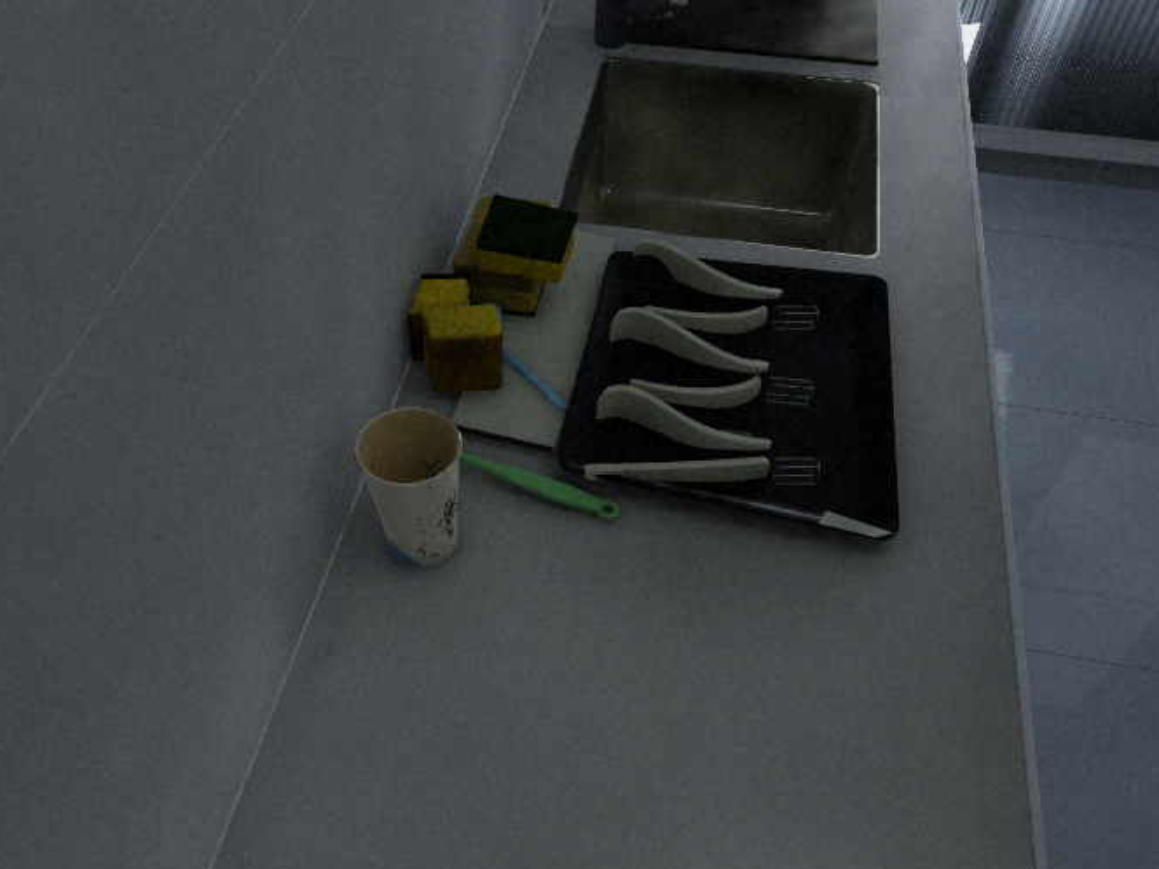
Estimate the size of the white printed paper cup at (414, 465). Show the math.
Actual span ≈ 13.9 cm
Endpoints: (393, 410), (450, 554)
Span in the image = sqrt((450 - 393)^2 + (554 - 410)^2) = 155 px
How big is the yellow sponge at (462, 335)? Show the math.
Actual span ≈ 8.3 cm
Endpoints: (461, 305), (466, 390)
Span in the image = sqrt((466 - 461)^2 + (390 - 305)^2) = 85 px
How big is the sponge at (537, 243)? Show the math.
Actual span ≈ 9.5 cm
Endpoints: (481, 230), (572, 251)
Span in the image = sqrt((572 - 481)^2 + (251 - 230)^2) = 93 px
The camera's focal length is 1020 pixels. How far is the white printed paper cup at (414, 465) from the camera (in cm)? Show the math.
Depth = focal length * actual span / span in the image = 1020 * 13.9 / 155 = 91.5 cm
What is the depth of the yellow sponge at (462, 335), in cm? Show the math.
Depth = focal length * actual span / span in the image = 1020 * 8.3 / 85 = 99.6 cm
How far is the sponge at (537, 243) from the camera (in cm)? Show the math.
Depth = focal length * actual span / span in the image = 1020 * 9.5 / 93 = 104.2 cm
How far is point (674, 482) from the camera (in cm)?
96.2
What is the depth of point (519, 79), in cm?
139.8
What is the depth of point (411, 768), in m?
0.795
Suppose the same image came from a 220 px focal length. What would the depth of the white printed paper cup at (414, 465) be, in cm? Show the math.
Depth = focal length * actual span / span in the image = 220 * 13.9 / 155 = 19.7 cm
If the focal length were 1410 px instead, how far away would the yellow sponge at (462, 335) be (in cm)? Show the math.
Depth = focal length * actual span / span in the image = 1410 * 8.3 / 85 = 137.7 cm
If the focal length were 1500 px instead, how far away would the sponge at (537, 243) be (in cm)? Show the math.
Depth = focal length * actual span / span in the image = 1500 * 9.5 / 93 = 153.2 cm
